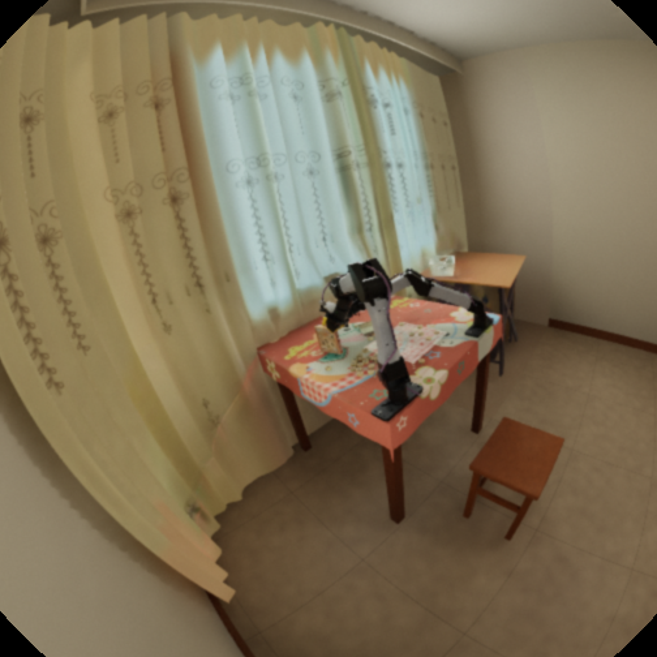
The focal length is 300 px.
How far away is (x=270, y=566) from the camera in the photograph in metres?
1.112

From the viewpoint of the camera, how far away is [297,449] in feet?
6.139

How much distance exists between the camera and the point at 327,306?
122.8cm

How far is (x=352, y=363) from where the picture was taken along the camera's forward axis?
4.004ft

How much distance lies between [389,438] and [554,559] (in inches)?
41.95

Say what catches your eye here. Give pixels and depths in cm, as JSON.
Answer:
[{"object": "pink board sheet", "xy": [420, 344], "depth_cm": 125.5}, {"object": "red brown printed box", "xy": [335, 347], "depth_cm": 130.0}, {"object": "whitish container", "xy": [445, 273], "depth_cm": 210.4}]

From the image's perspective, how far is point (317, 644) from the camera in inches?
28.32

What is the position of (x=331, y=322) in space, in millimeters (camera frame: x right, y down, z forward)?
(13, -23, 1190)

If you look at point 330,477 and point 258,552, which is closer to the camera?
point 258,552

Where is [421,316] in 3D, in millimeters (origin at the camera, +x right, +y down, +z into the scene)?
(490, -65, 1519)

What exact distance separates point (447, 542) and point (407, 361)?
0.901m

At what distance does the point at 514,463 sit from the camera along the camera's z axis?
36.45 inches

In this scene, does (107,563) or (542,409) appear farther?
(542,409)

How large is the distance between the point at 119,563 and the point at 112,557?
0.029 metres

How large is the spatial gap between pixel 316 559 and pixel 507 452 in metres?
0.997

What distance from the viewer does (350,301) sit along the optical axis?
1.134 meters

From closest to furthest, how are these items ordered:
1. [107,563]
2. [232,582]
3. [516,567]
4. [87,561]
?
[87,561]
[107,563]
[516,567]
[232,582]

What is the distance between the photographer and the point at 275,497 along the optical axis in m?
1.525
